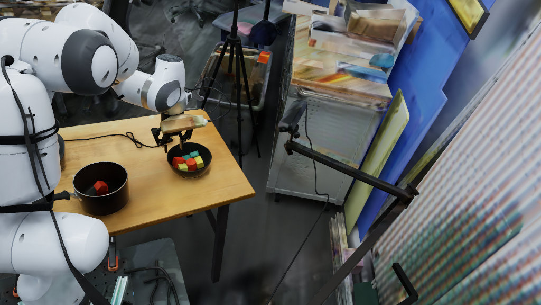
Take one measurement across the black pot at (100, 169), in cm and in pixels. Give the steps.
Physical size ≈ 18.2 cm
Edge pixels: (85, 212), (105, 160)
Size in pixels = √((105 − 85)² + (212 − 160)²) = 56 px
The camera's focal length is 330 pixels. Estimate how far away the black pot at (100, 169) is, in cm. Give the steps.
Depth = focal length × physical size ÷ size in pixels = 330 × 18.2 ÷ 56 = 107.2 cm
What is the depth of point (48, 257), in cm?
54.5
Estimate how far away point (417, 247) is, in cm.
149.3
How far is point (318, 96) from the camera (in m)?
1.603
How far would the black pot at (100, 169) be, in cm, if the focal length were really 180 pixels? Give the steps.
Depth = focal length × physical size ÷ size in pixels = 180 × 18.2 ÷ 56 = 58.5 cm
